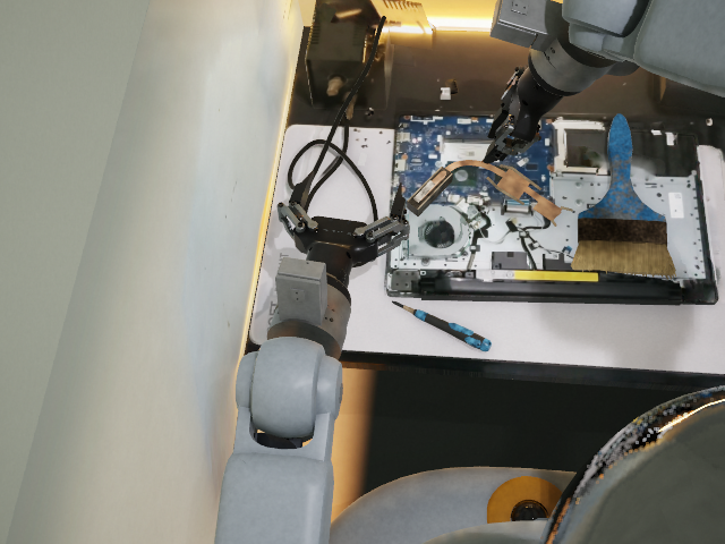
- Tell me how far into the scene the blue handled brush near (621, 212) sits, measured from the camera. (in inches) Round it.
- 43 inches
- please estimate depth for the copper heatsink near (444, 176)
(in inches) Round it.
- 44 inches
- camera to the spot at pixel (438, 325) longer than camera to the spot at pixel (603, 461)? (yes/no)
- yes
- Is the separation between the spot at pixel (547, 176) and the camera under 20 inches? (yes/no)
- no
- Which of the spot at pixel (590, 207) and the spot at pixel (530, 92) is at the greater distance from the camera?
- the spot at pixel (590, 207)
